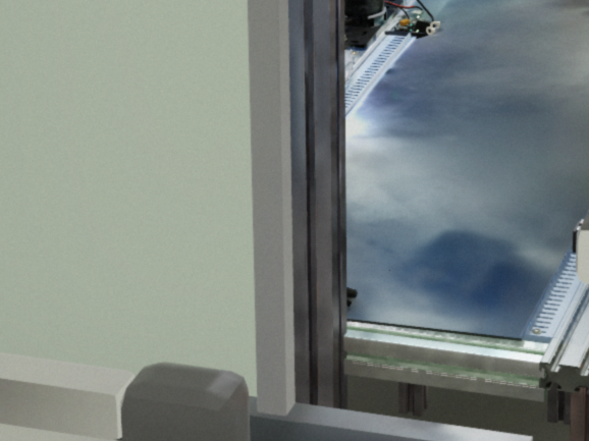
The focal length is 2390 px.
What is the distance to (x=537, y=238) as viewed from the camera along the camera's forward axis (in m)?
2.679

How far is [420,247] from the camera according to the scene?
8.750 ft

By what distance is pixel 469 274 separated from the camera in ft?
8.528

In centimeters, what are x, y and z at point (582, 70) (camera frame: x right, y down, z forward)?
(38.0, -19.8, 316.5)

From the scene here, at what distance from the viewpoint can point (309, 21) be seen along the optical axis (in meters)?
2.328

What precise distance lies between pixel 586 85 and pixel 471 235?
49.9cm

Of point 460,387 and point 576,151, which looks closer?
point 460,387

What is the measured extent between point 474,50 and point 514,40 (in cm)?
6.7

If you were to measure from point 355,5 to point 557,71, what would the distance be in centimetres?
32.2

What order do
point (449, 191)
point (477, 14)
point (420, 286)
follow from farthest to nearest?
point (477, 14), point (449, 191), point (420, 286)

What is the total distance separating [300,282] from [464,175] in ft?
1.561

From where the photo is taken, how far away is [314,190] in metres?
2.400

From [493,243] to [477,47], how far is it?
2.126 ft

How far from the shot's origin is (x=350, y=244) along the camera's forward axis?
268.1cm

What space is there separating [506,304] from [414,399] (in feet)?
4.498

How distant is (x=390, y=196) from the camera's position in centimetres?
280.4

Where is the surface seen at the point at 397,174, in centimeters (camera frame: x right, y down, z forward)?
(12.4, -5.5, 286.2)

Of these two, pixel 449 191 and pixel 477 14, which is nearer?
pixel 449 191

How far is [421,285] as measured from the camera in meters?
2.578

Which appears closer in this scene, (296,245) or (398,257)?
(296,245)

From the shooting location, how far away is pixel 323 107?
2.348 m

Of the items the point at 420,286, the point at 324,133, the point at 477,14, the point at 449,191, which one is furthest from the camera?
the point at 477,14

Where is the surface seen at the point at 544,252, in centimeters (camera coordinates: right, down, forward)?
(27.6, 3.5, 264.6)
